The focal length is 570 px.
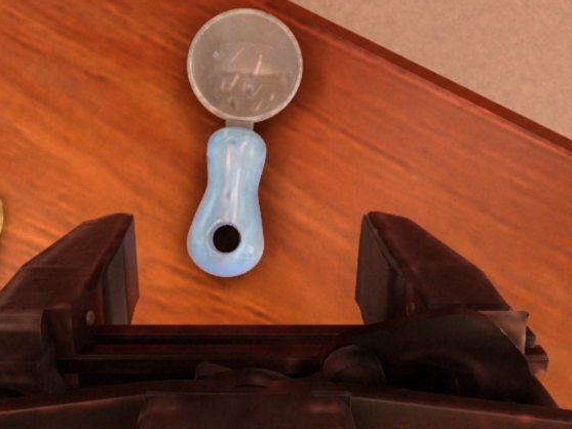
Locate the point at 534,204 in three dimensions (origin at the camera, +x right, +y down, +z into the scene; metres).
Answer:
(0.082, -0.003, 0.196)

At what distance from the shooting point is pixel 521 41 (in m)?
0.892

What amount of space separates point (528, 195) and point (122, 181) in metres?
0.135

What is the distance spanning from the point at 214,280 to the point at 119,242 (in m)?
0.071

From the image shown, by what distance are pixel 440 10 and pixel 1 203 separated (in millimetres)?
841

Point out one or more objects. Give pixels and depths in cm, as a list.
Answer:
- scoop (259, 81): 19.6 cm

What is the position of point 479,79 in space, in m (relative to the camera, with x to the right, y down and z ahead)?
(0.288, -0.202, 0.879)

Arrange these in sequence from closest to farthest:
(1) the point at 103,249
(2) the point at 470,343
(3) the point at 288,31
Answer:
(2) the point at 470,343
(1) the point at 103,249
(3) the point at 288,31

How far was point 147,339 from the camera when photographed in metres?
0.102

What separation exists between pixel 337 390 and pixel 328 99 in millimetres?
136

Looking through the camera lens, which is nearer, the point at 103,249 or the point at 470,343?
the point at 470,343

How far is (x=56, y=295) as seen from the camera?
0.309ft

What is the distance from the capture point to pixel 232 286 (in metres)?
0.186

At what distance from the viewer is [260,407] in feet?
0.243

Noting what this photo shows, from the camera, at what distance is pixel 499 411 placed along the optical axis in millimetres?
81

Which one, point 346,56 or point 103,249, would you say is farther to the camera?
point 346,56

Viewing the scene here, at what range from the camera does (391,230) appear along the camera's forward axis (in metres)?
0.125

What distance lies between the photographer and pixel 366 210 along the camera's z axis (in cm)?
19.3
